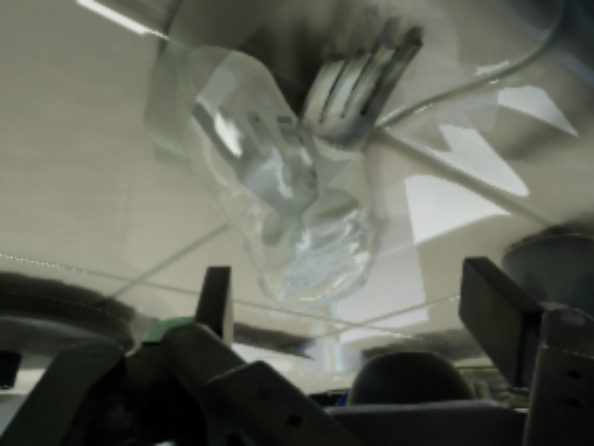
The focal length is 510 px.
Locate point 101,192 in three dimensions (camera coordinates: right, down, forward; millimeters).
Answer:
(-65, -11, 168)

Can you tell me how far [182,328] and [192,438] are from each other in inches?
0.95

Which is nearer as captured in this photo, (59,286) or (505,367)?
(505,367)

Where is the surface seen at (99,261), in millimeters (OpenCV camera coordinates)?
(-86, 16, 222)

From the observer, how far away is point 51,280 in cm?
24.1

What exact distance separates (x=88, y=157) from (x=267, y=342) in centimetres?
25.0

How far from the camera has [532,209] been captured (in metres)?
0.194

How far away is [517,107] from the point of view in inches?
5.06

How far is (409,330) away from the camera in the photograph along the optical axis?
35.5 cm

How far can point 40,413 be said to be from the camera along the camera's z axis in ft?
0.292

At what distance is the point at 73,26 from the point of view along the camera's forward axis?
0.104 meters

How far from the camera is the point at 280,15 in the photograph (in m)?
0.104

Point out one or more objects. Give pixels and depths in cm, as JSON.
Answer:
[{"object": "crumpled plastic packet", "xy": [299, 215], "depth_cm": 15.2}]

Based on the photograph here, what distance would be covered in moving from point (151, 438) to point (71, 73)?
0.083 metres

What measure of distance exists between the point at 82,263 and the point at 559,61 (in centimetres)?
19.5

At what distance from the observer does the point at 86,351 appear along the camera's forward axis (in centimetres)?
10.7
